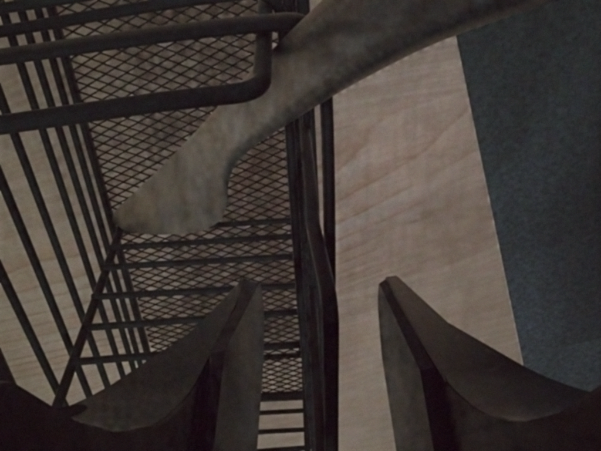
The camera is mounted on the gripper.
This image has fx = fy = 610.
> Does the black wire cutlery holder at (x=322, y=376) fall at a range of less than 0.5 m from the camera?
Yep
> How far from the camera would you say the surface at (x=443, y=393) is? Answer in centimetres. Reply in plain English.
The camera sees the surface at (x=443, y=393) at a depth of 8.5 cm.
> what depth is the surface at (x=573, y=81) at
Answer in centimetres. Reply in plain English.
Looking through the camera, the surface at (x=573, y=81) is about 88.9 cm away.
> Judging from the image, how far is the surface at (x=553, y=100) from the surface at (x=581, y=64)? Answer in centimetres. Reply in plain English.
As the crow flies, the surface at (x=553, y=100) to the surface at (x=581, y=64) is 6.1 cm.
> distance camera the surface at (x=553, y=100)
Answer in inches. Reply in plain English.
In this image, the depth of the surface at (x=553, y=100) is roughly 35.7 in.
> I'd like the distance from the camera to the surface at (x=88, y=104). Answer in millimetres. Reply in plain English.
Relative to the camera, the surface at (x=88, y=104) sits at a depth of 87 mm.
